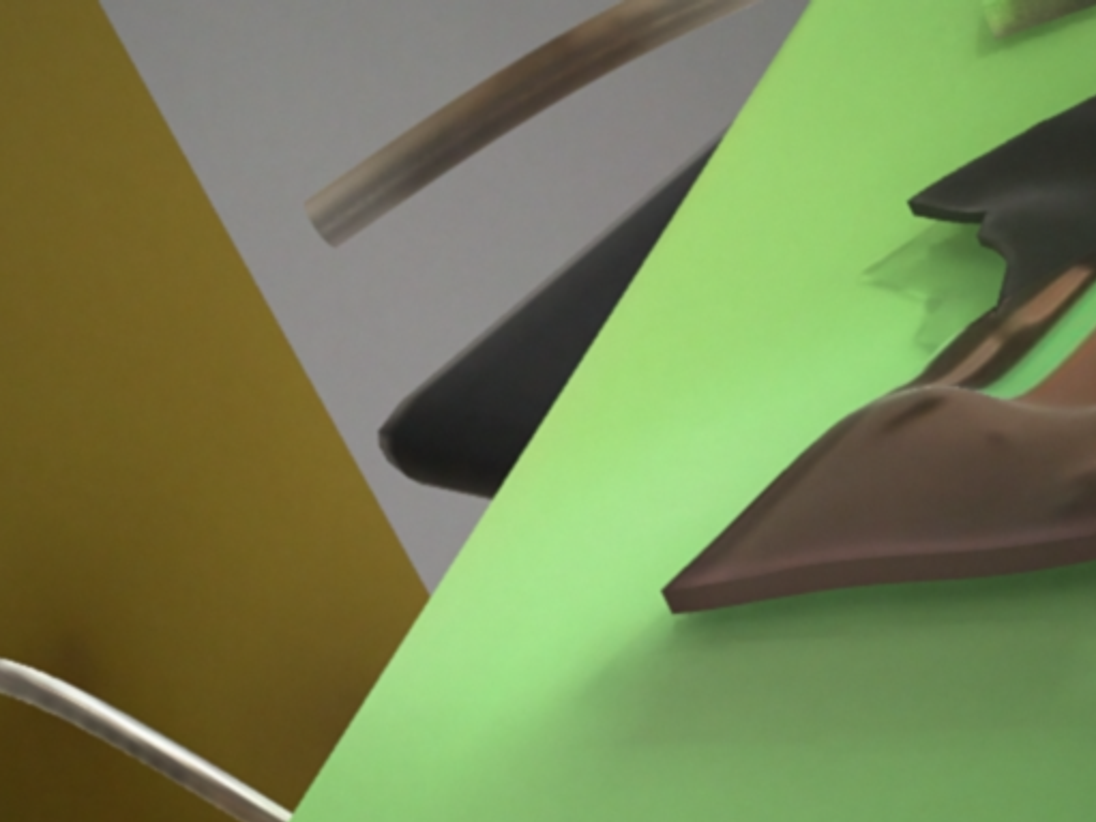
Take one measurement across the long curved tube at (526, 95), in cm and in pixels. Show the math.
Actual span ≈ 1.8 cm
Opposite edges: (508, 64), (538, 115)
Apparent span = √((538 − 508)² + (115 − 64)²) = 59 px
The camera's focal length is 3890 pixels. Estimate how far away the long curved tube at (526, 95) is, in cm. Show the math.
Distance from the camera = focal length × actual span / apparent span = 3890 × 1.8 / 59 = 118.7 cm
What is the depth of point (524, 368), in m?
1.717
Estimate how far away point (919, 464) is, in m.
0.711
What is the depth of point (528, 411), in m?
1.680
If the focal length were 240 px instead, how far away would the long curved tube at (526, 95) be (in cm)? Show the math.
Distance from the camera = focal length × actual span / apparent span = 240 × 1.8 / 59 = 7.3 cm
